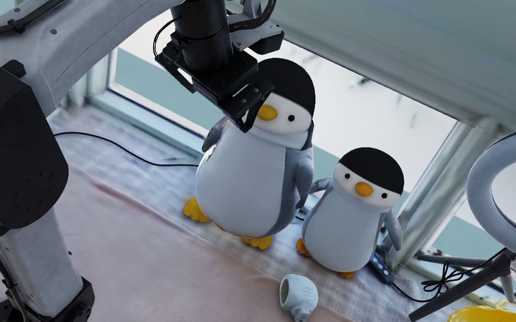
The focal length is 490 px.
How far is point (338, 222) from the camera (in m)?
0.818
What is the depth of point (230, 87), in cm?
54.7
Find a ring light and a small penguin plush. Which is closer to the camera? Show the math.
Ring light: at (493, 167), depth ≈ 61.2 cm
Small penguin plush: at (345, 197), depth ≈ 79.7 cm
Comparison: 61.2 < 79.7
Closer: ring light
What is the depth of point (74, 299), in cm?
54.0
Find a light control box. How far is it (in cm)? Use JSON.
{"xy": [379, 266], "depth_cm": 90.0}
